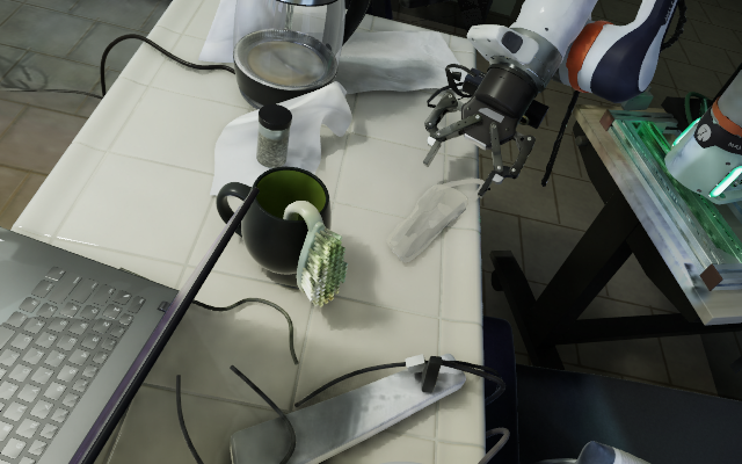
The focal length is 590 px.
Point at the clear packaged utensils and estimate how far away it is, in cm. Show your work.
Location: (413, 234)
Edges: (420, 198), (447, 225)
Size in pixels = √((447 - 420)² + (225 - 198)²) = 38 px
Physical size ≈ 5.4 cm
Distance = focal length · physical size / size in pixels = 590 · 5.4 / 38 = 83.8 cm
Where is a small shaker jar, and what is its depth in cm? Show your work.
Location: (275, 158)
Edges: (257, 145), (287, 147)
Size in pixels = √((287 - 257)² + (147 - 145)²) = 30 px
Physical size ≈ 4.0 cm
Distance = focal length · physical size / size in pixels = 590 · 4.0 / 30 = 78.7 cm
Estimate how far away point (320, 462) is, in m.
0.573
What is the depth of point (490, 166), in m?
2.416
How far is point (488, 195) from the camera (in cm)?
229.7
